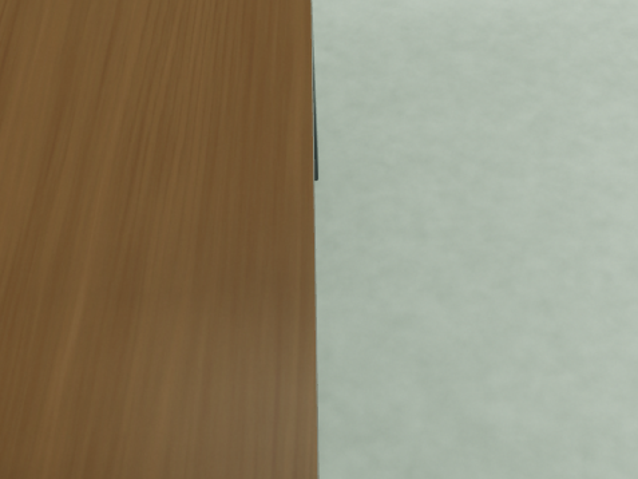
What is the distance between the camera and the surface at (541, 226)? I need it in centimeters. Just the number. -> 129.0
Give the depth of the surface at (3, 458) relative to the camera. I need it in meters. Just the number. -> 0.294
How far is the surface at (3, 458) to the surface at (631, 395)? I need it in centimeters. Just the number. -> 94.0
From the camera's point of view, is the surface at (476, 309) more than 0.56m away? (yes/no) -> Yes
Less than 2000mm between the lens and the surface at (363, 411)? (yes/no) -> Yes
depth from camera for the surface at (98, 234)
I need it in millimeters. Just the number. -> 342
